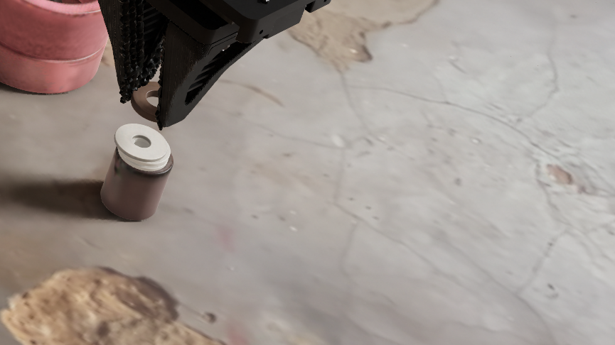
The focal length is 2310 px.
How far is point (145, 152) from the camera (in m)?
1.054
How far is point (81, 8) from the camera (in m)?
1.106
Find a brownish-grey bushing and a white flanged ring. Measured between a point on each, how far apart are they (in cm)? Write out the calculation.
Brownish-grey bushing: at (140, 199), depth ~ 106.3 cm
White flanged ring: at (141, 155), depth ~ 105.2 cm
Difference in the image plane ~ 2.1 cm
Depth difference = 106.3 - 105.2 = 1.1 cm
Distance = sqrt(difference in the image plane**2 + depth difference**2) = sqrt(2.1**2 + 1.1**2) = 2.4 cm
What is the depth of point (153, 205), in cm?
107.0
